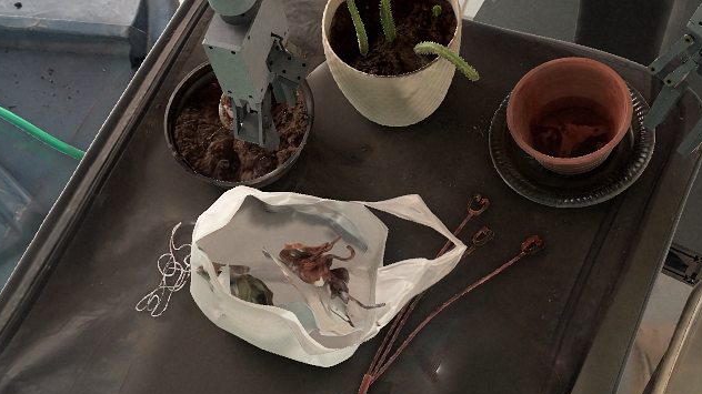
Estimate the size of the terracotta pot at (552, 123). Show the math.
Physical size ~ 13.1 cm
Edge pixels: (532, 156), (606, 65)
Size in pixels = sqrt((606 - 532)**2 + (156 - 65)**2) = 117 px
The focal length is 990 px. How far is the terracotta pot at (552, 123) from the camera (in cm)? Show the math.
Distance = focal length * physical size / size in pixels = 990 * 13.1 / 117 = 110.8 cm
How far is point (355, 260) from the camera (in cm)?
110.6
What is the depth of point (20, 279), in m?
1.133
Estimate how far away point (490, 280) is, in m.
1.087
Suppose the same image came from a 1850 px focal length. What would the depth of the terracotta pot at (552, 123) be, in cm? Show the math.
Distance = focal length * physical size / size in pixels = 1850 * 13.1 / 117 = 207.1 cm
